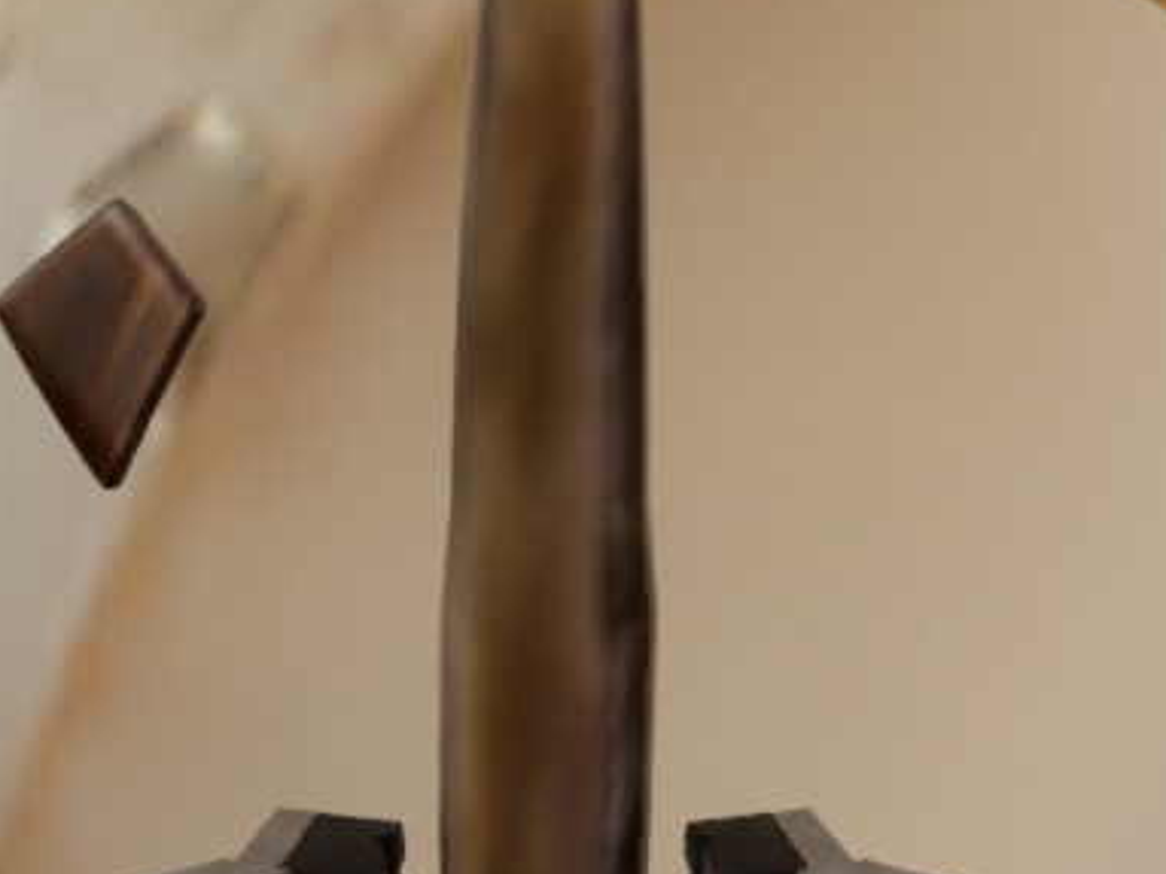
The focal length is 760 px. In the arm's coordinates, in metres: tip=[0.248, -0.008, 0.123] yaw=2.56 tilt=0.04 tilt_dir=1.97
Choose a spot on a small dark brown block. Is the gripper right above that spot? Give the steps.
Small dark brown block: pixel (141, 306)
Spot straight below the gripper: (535, 719)
Error right in the picture ≈ -0.075 m
Error up in the picture ≈ 0.076 m
Picture right, in the arm's axes = (cos(yaw), sin(yaw)) = (cos(2.56), sin(2.56)) = (-0.836, 0.549)
Picture up, in the arm's axes = (-sin(yaw), cos(yaw)) = (-0.549, -0.836)
Move = error right × picture right + error up × picture up = -0.075 × (-0.836, 0.549) + 0.076 × (-0.549, -0.836) = (0.021, -0.105) m
Goal = tip + move = (0.248, -0.008) + (0.021, -0.105) = (0.269, -0.113) m
Distance to move = √(0.021² + (-0.105)²) = 0.107 m
Lined up (within 0.02 m)? 0.107 ≥ 0.02, so no
